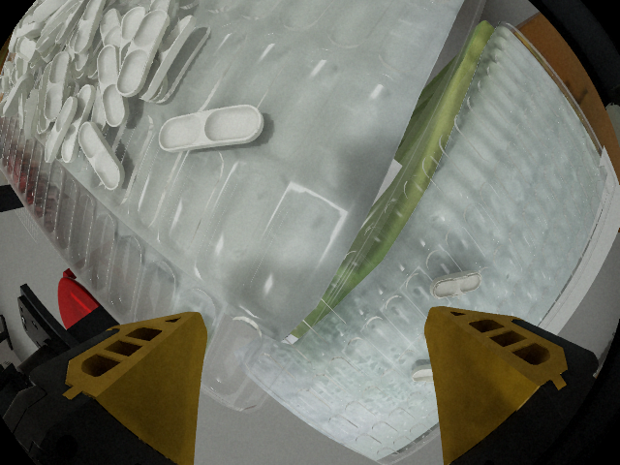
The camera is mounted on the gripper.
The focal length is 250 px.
1. Q: distance between pixel (46, 293) and the white insert located at (244, 128)?
1792 mm
2. Need to know if pixel (51, 305) is further from the camera than the white insert located at (244, 128).
Yes
3. What distance is pixel (49, 148) from the camera at?
118 mm
4. How far apart are pixel (175, 429) and pixel (164, 126) in real space, point to point?
144 mm
5. Which object lies further away from the lens, pixel (46, 293) or pixel (164, 126)?
Pixel (46, 293)
